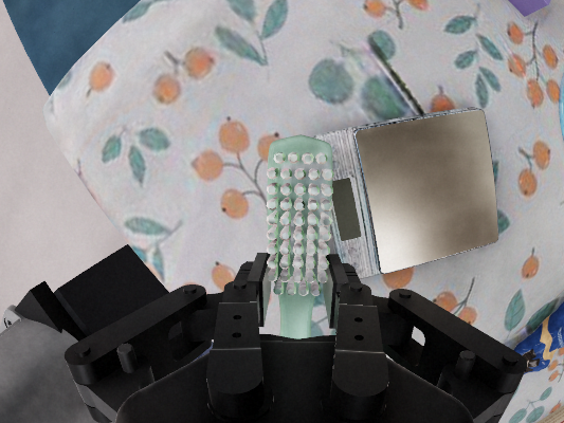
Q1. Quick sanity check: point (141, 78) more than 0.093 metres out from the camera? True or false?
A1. True.

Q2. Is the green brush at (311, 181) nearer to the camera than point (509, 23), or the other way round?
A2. The green brush at (311, 181).

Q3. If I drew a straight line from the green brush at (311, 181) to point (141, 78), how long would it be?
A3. 0.156 metres.

